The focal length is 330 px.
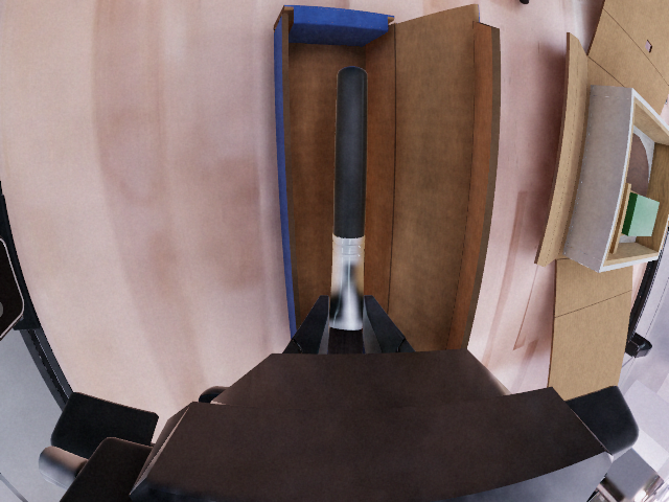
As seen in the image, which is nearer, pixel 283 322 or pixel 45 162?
pixel 45 162

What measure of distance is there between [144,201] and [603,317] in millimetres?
438

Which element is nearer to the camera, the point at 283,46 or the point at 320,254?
the point at 283,46

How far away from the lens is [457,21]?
0.089 m

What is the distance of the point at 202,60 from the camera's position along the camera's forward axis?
12.3cm

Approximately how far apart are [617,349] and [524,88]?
0.366 metres

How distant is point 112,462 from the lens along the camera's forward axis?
2.6cm

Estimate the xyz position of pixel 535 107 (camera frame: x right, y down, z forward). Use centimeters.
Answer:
(14.2, -10.2, 18.9)

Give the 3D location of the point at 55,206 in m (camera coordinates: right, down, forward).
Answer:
(-0.135, -0.022, 0.121)

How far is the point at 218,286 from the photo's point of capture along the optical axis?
164mm

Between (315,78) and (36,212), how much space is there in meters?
0.154

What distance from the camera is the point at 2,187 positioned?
4.14 inches

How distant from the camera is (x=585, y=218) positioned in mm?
223

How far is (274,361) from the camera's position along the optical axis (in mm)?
38

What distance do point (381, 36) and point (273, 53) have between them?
50 mm

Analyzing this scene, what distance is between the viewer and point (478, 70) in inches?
3.42

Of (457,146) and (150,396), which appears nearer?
(457,146)
